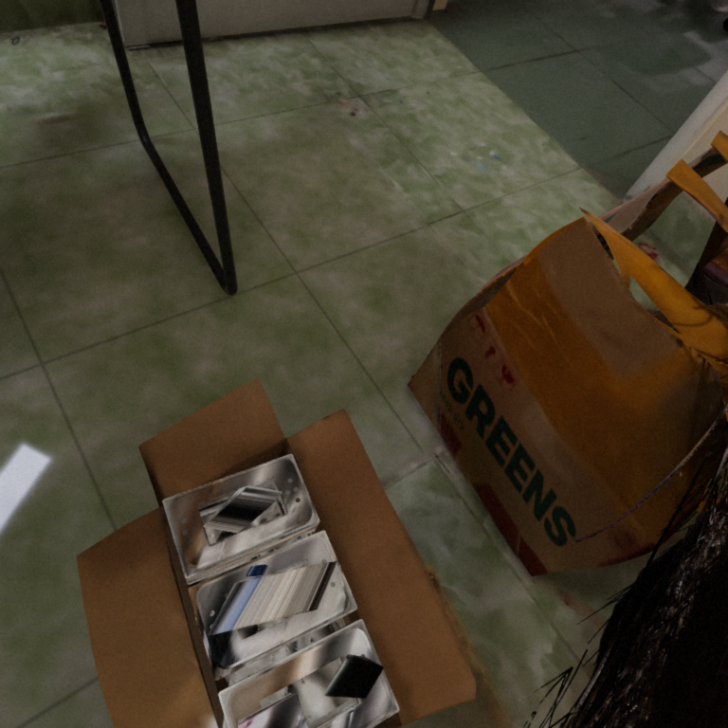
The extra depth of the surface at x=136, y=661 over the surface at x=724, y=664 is 11cm.
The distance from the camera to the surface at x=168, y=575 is 46cm.
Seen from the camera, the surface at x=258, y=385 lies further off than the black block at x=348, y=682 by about 14cm.
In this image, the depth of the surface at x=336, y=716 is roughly 40cm.
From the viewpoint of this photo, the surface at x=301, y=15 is 126cm away.
